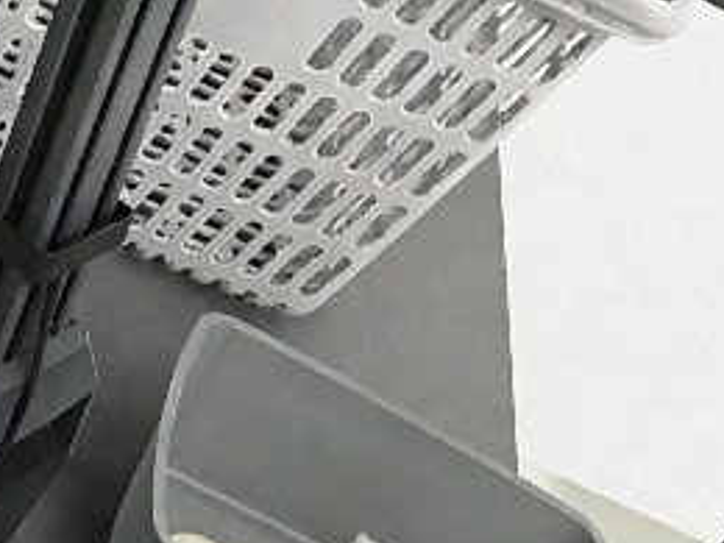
Estimate, in the real 3D scene, the distance from the point at <318, 477> to the grey shopping basket seen at <263, 20>.
Options: 0.046 m | 0.399 m | 0.095 m | 0.195 m
=> 0.195 m
What's the distance between the point at <148, 357> and the point at <193, 40>?
Options: 0.250 m | 1.158 m | 0.538 m
=> 0.250 m
Say the depth of the grey shopping basket seen at <263, 20>.
Options: 1.014 m | 0.402 m | 1.610 m | 0.639 m
=> 1.014 m
How far does the point at <483, 527> sit from the point at <1, 433>?
Options: 0.387 m | 0.209 m
=> 0.387 m
how far away is the point at <185, 213> from the camera in this shot
Options: 0.643 m | 0.190 m | 0.349 m | 1.182 m
=> 1.182 m
